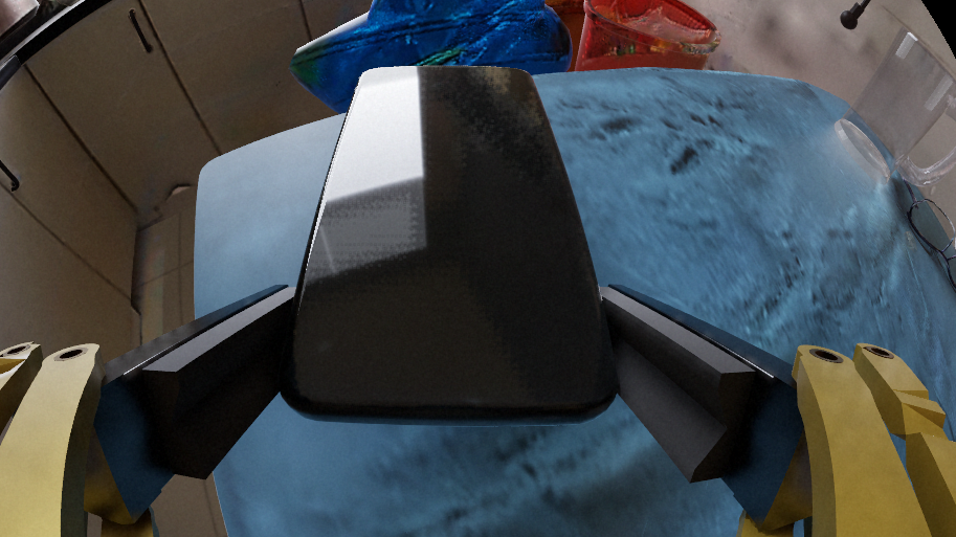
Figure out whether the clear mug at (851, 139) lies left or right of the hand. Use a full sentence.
To line up with the clear mug at (851, 139), the gripper must shift right.
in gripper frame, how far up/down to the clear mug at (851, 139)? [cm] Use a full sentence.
The up/down move of the end effector in its own frame that lines it up with the clear mug at (851, 139) is 14.6 centimetres up.
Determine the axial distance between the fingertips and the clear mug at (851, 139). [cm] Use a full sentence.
The along-axis distance from the fingertips to the clear mug at (851, 139) works out to 13.8 centimetres.
